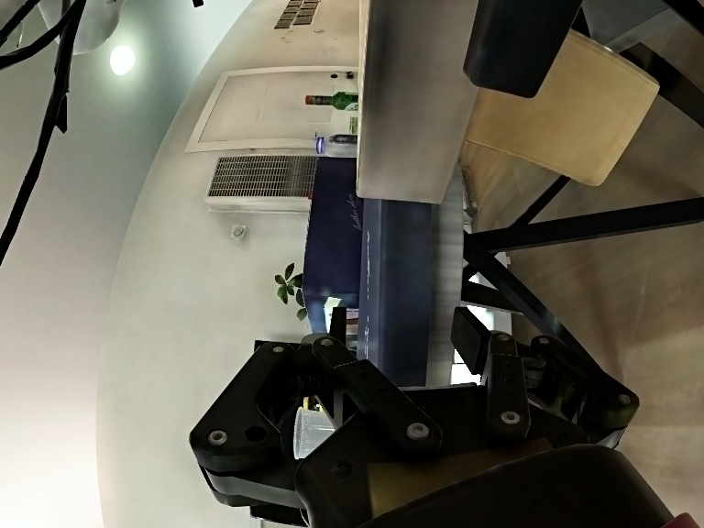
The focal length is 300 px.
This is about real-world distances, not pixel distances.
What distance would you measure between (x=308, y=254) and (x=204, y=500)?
5.811ft

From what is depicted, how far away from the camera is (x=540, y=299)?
108.4 centimetres

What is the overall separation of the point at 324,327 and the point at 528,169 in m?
1.173

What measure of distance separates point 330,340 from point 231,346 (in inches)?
66.07

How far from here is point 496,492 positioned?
0.029 m

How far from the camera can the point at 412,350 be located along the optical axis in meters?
0.160

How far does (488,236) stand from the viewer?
694 mm

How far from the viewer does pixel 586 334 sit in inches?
30.83

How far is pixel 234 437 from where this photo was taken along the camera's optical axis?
0.207 ft

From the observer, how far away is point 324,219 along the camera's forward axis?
504mm

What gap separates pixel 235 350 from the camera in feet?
5.190

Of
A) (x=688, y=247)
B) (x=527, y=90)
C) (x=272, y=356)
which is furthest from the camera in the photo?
(x=688, y=247)

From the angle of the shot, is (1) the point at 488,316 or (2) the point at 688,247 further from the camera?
(1) the point at 488,316

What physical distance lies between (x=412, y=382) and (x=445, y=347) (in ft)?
0.120

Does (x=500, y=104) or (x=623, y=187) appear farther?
(x=623, y=187)

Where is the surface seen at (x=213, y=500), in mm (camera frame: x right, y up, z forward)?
(-798, -1356, 1253)

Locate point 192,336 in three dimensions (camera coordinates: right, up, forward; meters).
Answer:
(-0.937, -0.429, 1.594)

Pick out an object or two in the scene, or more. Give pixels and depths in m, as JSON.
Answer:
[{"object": "green sauce bottle", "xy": [345, 102], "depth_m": 0.677}, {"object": "potted plant", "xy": [283, 291], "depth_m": 1.371}]
